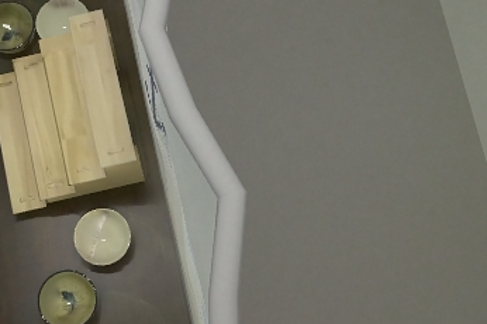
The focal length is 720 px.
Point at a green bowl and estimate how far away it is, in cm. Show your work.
Position in the image: (73, 289)
Edges: (38, 300), (97, 300)
Span in the image = 97 - 38 = 59 px
Physical span ≈ 11.2 cm
Distance from the camera = focal length · physical span / span in the image = 720 · 11.2 / 59 = 136.7 cm
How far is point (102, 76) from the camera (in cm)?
127.0
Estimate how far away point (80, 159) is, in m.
1.301
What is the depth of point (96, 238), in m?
1.428
